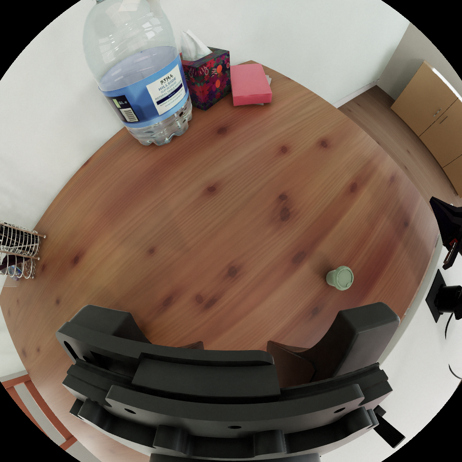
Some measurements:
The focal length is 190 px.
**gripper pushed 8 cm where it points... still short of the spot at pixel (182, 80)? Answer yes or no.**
Yes.

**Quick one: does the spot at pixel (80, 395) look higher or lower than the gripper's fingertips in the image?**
Lower.

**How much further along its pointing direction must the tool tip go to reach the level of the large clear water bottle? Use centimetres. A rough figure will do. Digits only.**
9

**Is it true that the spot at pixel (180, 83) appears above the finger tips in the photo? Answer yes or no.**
Yes.

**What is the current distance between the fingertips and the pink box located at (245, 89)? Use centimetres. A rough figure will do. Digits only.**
45

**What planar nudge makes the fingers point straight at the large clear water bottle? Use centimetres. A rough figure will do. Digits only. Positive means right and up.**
(-13, 30)

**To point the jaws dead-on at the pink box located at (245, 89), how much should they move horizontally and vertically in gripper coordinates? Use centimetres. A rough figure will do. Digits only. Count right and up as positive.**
(2, 33)

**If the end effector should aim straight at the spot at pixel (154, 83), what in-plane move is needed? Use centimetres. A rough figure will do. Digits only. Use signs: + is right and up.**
(-12, 28)

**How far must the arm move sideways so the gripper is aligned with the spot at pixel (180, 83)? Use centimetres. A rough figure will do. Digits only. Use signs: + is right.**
-9

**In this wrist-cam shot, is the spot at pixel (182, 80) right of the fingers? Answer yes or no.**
No.

